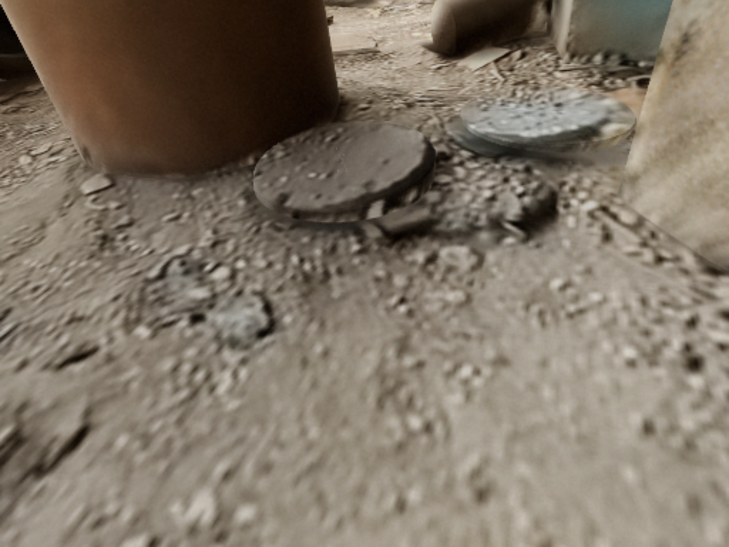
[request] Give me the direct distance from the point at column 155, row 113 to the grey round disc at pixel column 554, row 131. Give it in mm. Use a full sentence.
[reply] The distance of the point at column 155, row 113 from the grey round disc at pixel column 554, row 131 is about 188 millimeters.
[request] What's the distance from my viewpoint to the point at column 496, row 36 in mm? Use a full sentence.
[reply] From where the picture was taken, the point at column 496, row 36 is about 388 millimeters away.
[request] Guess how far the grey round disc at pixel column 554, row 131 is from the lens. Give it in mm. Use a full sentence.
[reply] Along the camera's viewing axis, the grey round disc at pixel column 554, row 131 is 210 millimeters out.
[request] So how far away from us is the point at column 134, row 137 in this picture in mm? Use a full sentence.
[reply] The point at column 134, row 137 has a depth from the camera of 222 millimeters.
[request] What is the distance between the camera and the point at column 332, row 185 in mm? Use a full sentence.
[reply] The picture puts the point at column 332, row 185 at a depth of 195 millimeters.
